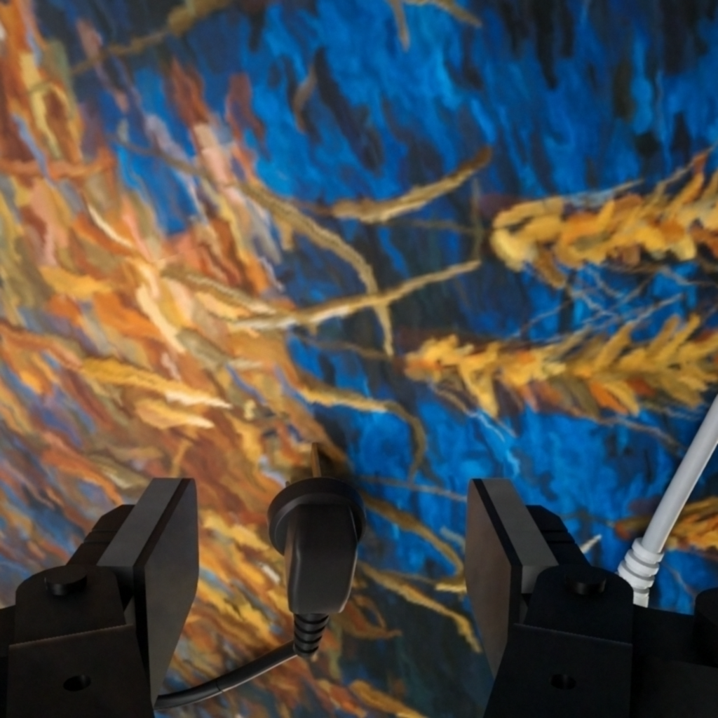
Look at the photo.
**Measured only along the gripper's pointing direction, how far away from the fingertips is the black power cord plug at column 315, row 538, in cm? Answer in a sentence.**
The approach depth from the fingertips to the black power cord plug at column 315, row 538 is about 10.4 cm.

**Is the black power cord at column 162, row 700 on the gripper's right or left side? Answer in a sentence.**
Measured against the claw, the black power cord at column 162, row 700 lies left.

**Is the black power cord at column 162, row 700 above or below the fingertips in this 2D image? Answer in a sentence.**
In the 2D image, the black power cord at column 162, row 700 is below the fingertips.

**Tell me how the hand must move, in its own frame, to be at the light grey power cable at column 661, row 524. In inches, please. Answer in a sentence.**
Move the gripper 4.4 in right, 2.3 in down and 5.3 in forward.

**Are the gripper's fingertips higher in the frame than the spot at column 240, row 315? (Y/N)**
N.

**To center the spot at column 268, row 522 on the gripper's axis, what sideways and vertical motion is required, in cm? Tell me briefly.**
Go 2.2 cm left and 4.9 cm down.

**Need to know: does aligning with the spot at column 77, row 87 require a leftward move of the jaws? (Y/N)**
Y

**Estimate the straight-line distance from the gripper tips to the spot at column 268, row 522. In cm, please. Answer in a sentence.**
The distance from the fingertips to the spot at column 268, row 522 is 13.0 cm.

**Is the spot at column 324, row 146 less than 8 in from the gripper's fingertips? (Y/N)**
Y

